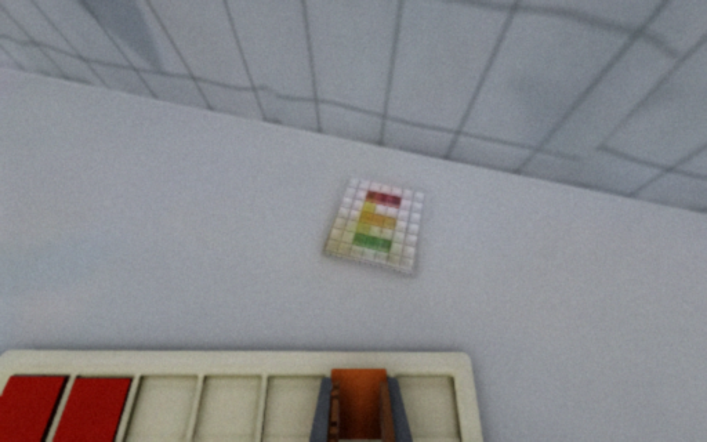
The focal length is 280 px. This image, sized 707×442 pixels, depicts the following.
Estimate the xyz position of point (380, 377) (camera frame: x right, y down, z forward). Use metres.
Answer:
(0.012, 0.069, 0.125)

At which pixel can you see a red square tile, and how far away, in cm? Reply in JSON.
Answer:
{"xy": [100, 395], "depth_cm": 12.4}

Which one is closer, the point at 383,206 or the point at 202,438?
the point at 202,438

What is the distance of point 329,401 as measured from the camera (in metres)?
0.104

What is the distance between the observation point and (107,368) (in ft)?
0.426

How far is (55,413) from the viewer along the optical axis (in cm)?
12.4

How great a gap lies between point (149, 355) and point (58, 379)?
39 mm

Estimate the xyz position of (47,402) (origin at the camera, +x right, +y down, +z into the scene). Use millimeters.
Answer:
(-134, 79, 123)

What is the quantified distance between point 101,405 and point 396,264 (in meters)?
0.148

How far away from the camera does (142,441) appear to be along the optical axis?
12.1 centimetres

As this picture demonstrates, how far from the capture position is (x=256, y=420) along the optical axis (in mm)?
122

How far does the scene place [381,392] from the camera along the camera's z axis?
10.7cm

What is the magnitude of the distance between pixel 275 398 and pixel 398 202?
0.389 ft

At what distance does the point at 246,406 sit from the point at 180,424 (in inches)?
1.13

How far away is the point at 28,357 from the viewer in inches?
5.19

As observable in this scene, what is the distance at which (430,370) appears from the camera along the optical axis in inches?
5.09

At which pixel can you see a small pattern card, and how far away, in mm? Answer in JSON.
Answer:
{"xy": [373, 218], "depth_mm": 166}

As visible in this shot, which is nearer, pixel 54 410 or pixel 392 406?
pixel 392 406

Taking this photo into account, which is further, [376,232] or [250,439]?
[376,232]
